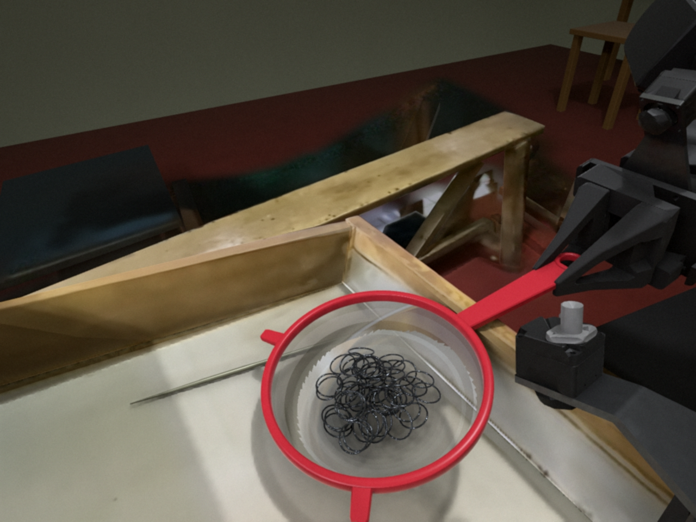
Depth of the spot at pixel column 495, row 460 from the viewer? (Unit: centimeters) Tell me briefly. About 25.9 cm from the camera.
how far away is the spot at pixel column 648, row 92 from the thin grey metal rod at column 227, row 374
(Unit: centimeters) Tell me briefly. My estimate is 32.5 cm.
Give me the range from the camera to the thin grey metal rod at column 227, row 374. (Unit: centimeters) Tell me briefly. Depth: 28.3 cm.
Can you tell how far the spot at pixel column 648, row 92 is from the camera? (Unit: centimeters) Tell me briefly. Approximately 25.1 cm.
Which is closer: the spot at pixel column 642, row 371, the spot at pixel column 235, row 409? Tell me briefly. It looks like the spot at pixel column 235, row 409 is nearer.
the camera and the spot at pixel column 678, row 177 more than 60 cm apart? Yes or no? No
